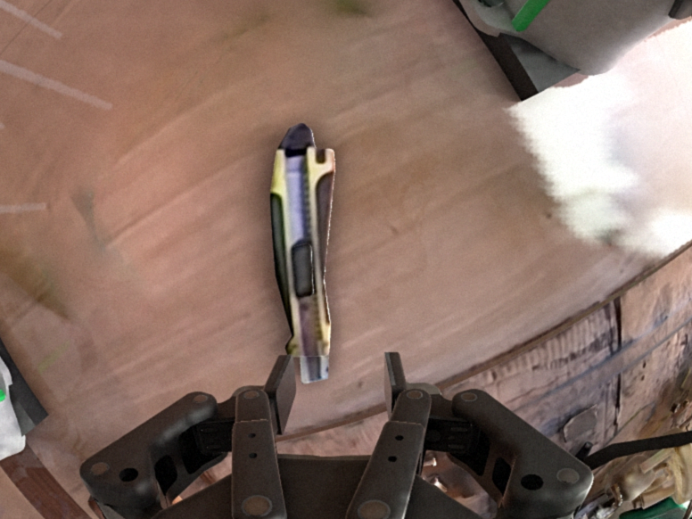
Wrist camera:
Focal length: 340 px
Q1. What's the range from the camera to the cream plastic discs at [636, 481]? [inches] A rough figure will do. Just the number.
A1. 8

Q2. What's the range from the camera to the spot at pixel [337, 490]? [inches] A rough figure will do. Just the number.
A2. 3

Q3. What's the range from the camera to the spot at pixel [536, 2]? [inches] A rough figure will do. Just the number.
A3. 5

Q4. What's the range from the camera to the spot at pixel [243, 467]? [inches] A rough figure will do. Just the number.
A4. 3

